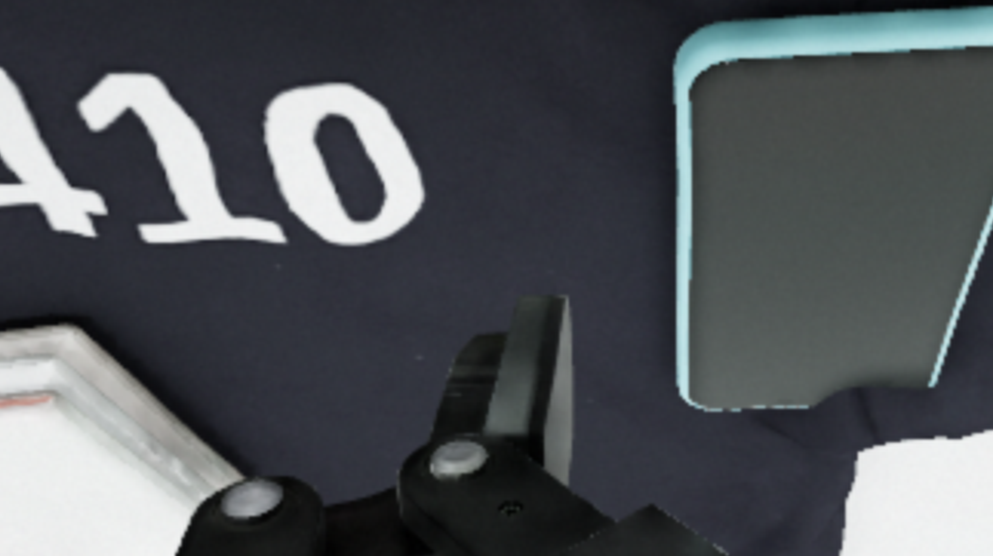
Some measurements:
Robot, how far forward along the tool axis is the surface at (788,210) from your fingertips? 7.6 centimeters
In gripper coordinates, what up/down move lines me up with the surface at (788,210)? down by 1.5 centimeters
